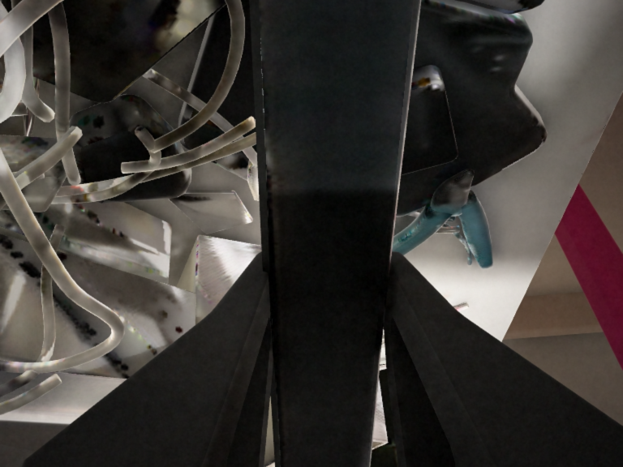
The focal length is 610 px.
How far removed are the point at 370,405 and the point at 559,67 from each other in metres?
0.15

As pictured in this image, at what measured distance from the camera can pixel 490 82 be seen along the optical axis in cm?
21.2

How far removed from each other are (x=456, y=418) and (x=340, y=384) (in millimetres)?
62

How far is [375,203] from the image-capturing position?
0.354 ft

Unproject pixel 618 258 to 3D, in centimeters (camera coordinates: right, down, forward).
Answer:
(29.3, 2.4, 58.2)

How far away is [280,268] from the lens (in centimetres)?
11.6

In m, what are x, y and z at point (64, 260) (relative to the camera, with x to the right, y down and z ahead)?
(-0.094, 0.010, 0.231)

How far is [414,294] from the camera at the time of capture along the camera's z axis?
107 millimetres

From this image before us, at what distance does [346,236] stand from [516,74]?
5.07 inches

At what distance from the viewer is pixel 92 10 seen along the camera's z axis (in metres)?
0.17

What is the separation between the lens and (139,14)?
169 millimetres

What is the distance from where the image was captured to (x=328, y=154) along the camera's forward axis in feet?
0.33

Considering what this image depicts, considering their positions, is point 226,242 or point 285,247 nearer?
point 285,247

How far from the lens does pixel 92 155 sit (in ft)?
0.73

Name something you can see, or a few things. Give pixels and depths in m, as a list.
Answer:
- teal cutting pliers (443, 199): 0.256 m

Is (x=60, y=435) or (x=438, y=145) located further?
(x=438, y=145)

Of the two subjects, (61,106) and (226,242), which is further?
(226,242)

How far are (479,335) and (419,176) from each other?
6.47 inches
